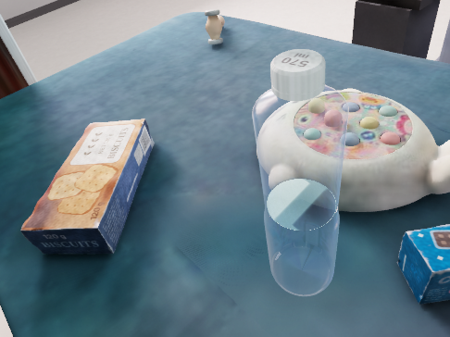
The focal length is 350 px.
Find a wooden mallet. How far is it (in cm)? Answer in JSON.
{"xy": [217, 22], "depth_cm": 77.5}
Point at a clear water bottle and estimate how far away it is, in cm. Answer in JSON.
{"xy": [295, 162], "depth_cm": 22.0}
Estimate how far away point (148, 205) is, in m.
0.464
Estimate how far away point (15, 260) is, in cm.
42.9
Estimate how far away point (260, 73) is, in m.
0.677
